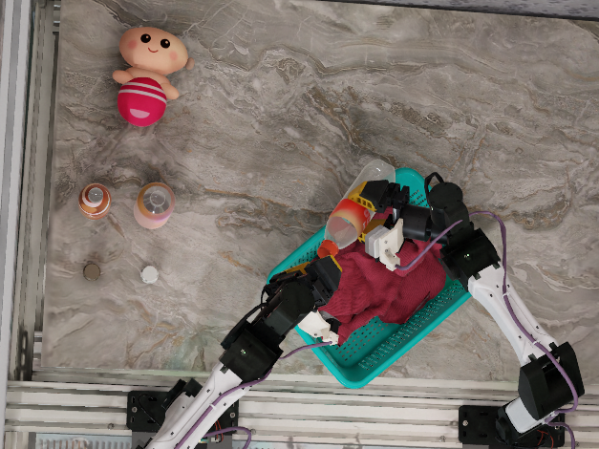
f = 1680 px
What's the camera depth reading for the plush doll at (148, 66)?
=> I'd estimate 3.03 metres.
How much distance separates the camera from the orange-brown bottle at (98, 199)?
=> 2.90 metres.
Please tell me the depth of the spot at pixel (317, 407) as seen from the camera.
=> 3.08 metres.
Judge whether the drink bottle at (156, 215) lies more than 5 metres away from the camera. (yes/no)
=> no
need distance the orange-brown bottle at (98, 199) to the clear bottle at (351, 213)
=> I'd say 0.44 metres.
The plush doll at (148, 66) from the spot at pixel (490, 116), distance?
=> About 0.66 metres.
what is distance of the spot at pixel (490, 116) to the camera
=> Roughly 3.18 metres from the viewpoint.
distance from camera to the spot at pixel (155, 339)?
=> About 3.05 metres.
